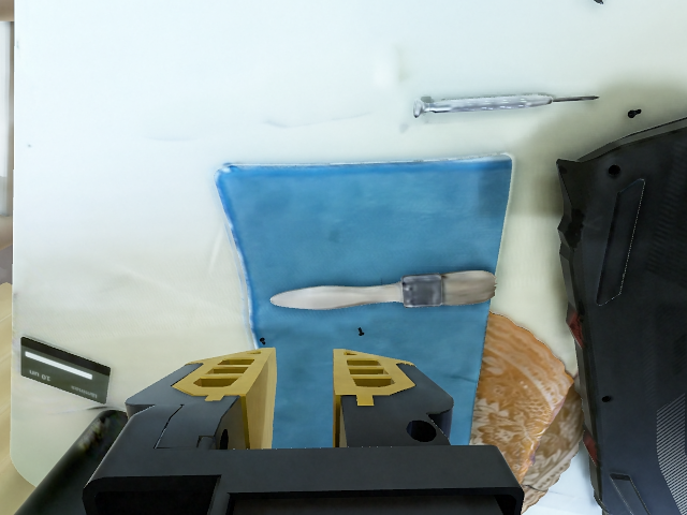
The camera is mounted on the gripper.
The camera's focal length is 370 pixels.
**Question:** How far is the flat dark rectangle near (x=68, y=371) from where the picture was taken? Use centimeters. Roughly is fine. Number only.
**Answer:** 34

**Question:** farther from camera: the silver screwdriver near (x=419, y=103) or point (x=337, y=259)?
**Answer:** point (x=337, y=259)

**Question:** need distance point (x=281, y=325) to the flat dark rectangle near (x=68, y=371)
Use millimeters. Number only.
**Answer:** 226

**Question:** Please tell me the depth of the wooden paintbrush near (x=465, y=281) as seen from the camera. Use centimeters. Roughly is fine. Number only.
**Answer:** 26

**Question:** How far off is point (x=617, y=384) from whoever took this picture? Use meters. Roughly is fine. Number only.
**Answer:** 0.28

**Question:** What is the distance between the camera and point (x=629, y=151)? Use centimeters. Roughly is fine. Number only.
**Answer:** 21

